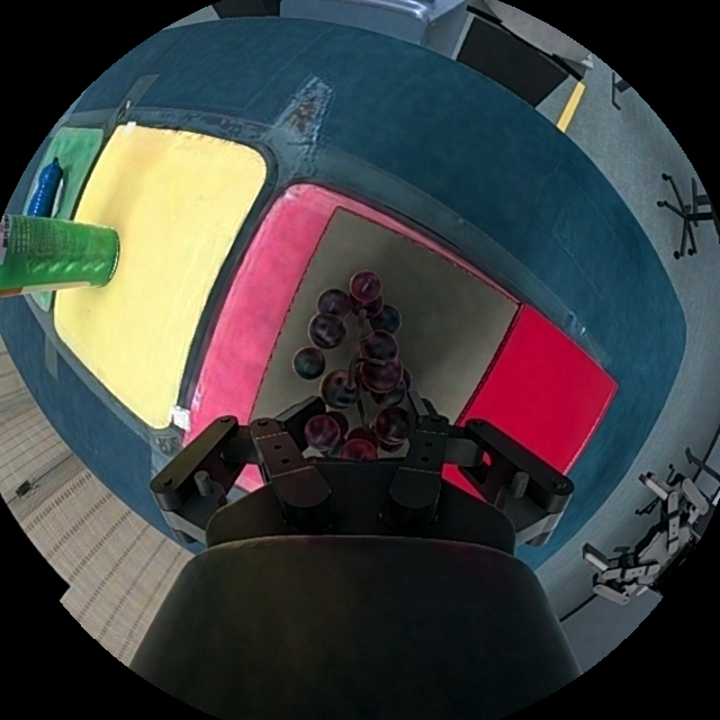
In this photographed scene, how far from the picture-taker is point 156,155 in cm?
15.0

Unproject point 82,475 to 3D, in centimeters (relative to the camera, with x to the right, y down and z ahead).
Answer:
(-60.3, 25.1, 30.7)

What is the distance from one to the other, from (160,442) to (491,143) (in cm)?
43.3

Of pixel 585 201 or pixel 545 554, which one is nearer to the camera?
pixel 585 201

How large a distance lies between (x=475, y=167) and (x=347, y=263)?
0.136m

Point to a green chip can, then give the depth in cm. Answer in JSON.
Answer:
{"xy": [96, 262], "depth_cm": 14.7}

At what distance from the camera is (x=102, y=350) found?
0.651 feet

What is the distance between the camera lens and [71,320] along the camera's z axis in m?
0.190

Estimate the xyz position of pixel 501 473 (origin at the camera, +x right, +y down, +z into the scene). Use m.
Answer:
(0.051, 0.041, 0.081)

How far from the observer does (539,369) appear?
0.597 ft

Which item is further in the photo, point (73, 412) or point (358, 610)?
point (73, 412)

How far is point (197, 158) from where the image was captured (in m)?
0.154

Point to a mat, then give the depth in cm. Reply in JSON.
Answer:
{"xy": [167, 185], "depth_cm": 15.9}

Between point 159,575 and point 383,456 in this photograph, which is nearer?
point 383,456

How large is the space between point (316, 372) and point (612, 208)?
0.336 metres

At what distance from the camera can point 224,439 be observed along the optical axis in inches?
3.76

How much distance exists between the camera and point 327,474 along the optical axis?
7.8 centimetres

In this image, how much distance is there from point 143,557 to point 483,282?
850 mm

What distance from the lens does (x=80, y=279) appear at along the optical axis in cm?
13.7
